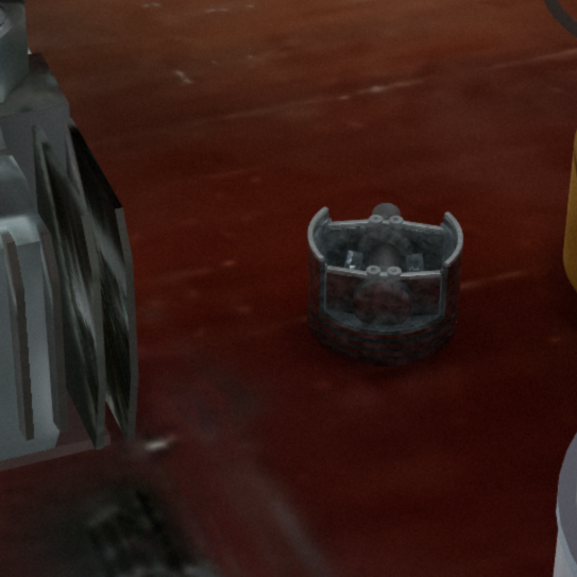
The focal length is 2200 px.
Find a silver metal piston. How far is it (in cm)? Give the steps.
Location: (414, 278)
Opposite edges: (307, 284), (460, 284)
Size in pixels = 460 - 307 = 153 px
Real size ≈ 4.9 cm
Distance from the camera = focal length · real size / size in pixels = 2200 · 4.9 / 153 = 70.5 cm
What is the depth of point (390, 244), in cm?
71.8
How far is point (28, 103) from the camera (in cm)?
64.8
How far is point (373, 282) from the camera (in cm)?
69.3
